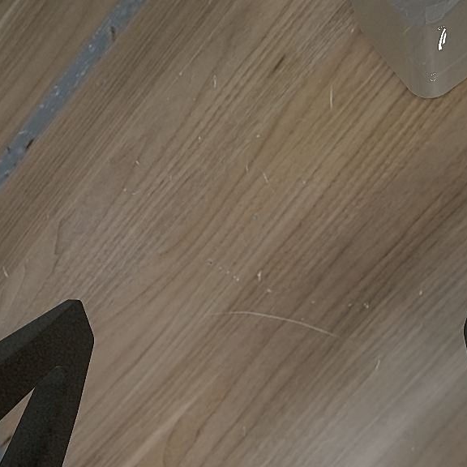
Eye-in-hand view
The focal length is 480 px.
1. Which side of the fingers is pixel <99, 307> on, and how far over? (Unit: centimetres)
14.1 to the left
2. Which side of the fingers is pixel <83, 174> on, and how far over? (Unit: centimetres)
16.0 to the left
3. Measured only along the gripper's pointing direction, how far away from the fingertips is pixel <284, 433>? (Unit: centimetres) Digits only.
9.4
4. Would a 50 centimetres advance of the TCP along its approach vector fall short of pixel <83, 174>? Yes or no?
no
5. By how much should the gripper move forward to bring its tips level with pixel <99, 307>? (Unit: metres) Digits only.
0.176
